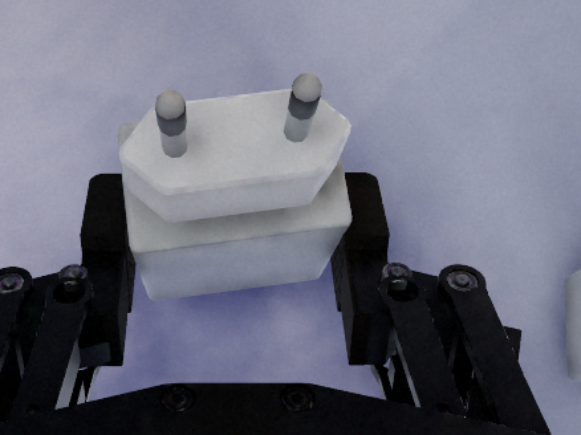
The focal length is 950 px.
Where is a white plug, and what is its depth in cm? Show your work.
Position in the image: (244, 208)
Edge pixels: (124, 200), (343, 173)
Apparent size = sqrt((343 - 124)**2 + (200 - 173)**2) = 221 px
Real size ~ 3.7 cm
Distance from the camera = focal length * real size / apparent size = 950 * 3.7 / 221 = 15.9 cm
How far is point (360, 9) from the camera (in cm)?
22.9
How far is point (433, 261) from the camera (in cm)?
21.0
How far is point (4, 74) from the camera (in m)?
0.224
